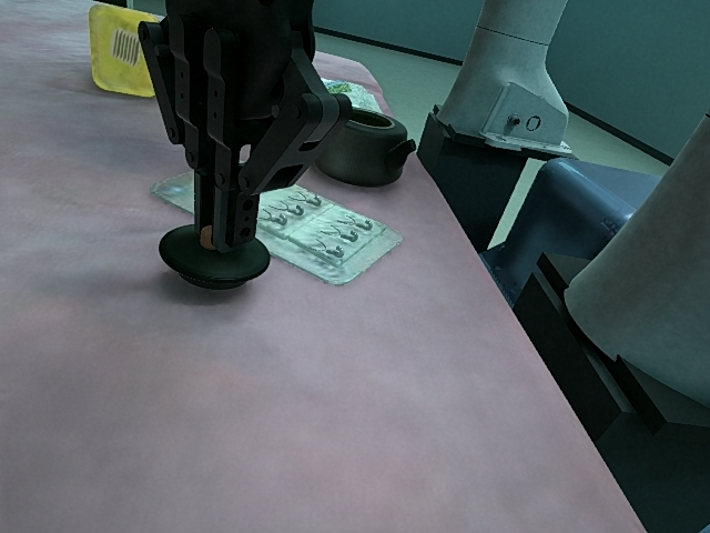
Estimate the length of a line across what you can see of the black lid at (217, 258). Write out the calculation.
Actual size ≈ 5.8 cm
Edge pixels: (158, 244), (265, 271)
Size in the image = √((265 - 158)² + (271 - 244)²) = 110 px
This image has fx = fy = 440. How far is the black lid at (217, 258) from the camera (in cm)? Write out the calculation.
Depth = focal length × actual size / size in the image = 440 × 5.8 / 110 = 23.2 cm
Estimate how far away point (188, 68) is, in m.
0.191
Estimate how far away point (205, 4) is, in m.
0.180
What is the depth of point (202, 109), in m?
0.205
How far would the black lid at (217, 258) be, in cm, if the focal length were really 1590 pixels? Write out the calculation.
Depth = focal length × actual size / size in the image = 1590 × 5.8 / 110 = 83.8 cm
